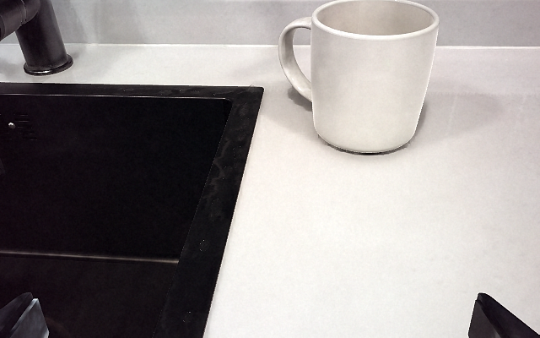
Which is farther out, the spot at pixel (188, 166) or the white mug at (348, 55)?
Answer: the spot at pixel (188, 166)
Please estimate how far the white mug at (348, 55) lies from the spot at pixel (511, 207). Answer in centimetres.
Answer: about 14.1 centimetres
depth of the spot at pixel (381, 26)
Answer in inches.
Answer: about 14.5 inches
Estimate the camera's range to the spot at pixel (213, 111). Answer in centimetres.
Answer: about 43.5 centimetres
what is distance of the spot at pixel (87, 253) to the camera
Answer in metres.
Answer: about 0.565 metres
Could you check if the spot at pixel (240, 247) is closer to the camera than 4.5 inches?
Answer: no
